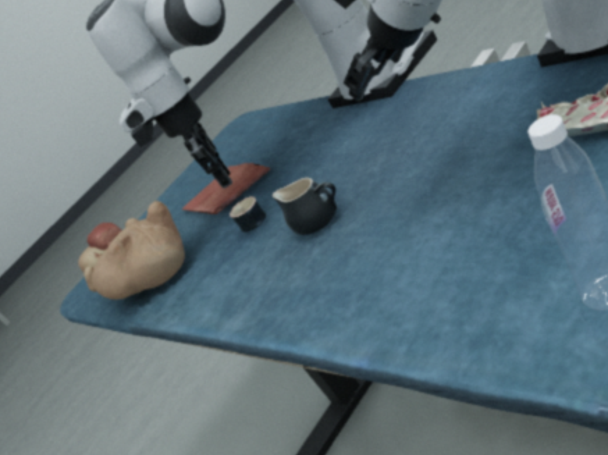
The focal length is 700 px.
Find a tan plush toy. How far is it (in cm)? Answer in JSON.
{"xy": [106, 253], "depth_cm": 127.3}
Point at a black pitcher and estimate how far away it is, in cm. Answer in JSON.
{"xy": [304, 217], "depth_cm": 114.2}
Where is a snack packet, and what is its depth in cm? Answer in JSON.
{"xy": [594, 117], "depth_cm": 93.9}
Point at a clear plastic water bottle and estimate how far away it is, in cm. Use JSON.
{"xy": [598, 265], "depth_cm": 69.0}
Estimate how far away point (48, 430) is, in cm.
276.8
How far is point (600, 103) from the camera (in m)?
0.96
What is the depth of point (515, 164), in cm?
100.9
